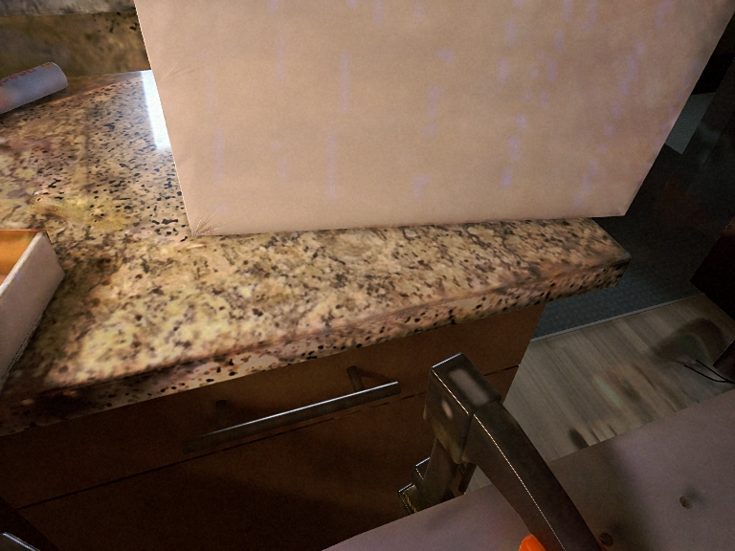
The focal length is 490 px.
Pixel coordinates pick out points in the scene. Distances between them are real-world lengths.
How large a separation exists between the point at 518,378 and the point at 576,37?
44.76 inches

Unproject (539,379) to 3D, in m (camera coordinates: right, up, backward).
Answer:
(0.467, -0.283, -1.346)

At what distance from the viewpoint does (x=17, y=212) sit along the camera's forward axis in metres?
0.418

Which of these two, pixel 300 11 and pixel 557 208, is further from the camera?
pixel 557 208

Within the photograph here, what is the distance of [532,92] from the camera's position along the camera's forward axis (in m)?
0.355

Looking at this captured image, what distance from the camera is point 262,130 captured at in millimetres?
347

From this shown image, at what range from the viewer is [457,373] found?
20.0cm

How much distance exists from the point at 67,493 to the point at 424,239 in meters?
0.392

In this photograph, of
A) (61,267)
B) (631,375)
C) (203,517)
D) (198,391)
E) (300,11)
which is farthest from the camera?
(631,375)

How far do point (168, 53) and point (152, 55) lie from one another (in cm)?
1.0

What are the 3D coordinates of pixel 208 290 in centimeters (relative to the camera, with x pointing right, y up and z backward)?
(-11.7, -1.1, -36.3)

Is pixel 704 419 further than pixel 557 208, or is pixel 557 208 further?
pixel 557 208

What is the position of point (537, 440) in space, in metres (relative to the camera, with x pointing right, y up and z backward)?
(0.417, -0.405, -1.214)

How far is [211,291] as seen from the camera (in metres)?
0.362

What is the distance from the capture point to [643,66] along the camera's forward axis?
35.4cm

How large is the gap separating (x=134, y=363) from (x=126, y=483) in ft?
0.734

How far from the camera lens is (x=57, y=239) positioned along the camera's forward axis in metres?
0.396

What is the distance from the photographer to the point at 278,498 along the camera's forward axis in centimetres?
60.0

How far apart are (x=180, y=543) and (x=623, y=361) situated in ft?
4.113

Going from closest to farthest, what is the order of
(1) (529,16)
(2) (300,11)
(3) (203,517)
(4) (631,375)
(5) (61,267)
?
(2) (300,11)
(1) (529,16)
(5) (61,267)
(3) (203,517)
(4) (631,375)

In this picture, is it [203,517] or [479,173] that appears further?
[203,517]

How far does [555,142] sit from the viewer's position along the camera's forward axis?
0.389 m

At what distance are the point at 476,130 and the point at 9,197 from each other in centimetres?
40.2
